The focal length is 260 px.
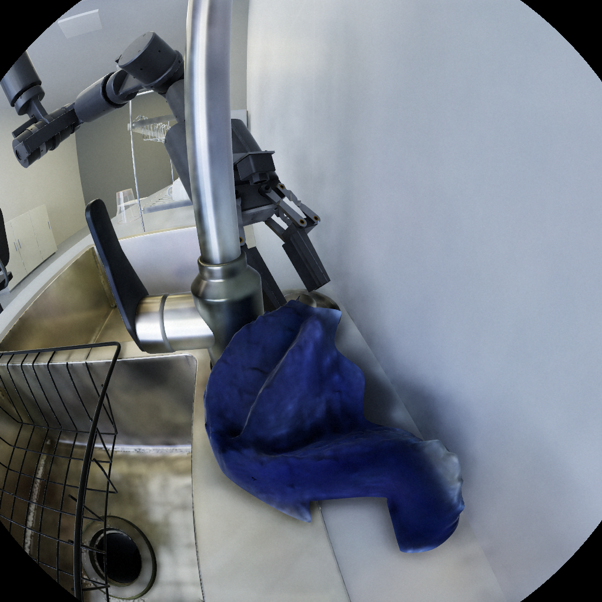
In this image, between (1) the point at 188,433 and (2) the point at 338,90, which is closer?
(2) the point at 338,90

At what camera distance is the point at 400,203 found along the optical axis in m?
0.139

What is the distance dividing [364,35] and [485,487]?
0.297 m

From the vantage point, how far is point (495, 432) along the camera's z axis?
8.0 cm

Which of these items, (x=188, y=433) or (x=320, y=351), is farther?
(x=188, y=433)

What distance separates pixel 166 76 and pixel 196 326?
1.027ft

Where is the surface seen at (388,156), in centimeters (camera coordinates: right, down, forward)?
(5.6, -9.2, 14.0)

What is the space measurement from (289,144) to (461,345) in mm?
441

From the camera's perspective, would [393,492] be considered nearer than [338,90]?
Yes

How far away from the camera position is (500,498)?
68mm

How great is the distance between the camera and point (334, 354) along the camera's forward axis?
0.131 m

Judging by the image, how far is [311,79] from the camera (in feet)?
0.779

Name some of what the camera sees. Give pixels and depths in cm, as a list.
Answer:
- steel tap valve (181,327): 14.2 cm
- black wire sink rack (83,480): 8.9 cm
- clear plastic cup (128,213): 61.1 cm
- navy blue cloth (310,404): 12.1 cm
- steel tap pipe (214,79): 8.1 cm

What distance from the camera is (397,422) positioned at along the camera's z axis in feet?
0.487

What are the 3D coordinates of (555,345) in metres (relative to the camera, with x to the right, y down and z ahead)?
(0.086, 0.015, 0.055)

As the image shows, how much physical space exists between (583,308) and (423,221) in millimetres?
93

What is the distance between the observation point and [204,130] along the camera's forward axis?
9.4 centimetres

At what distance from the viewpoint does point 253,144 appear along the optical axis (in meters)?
0.233
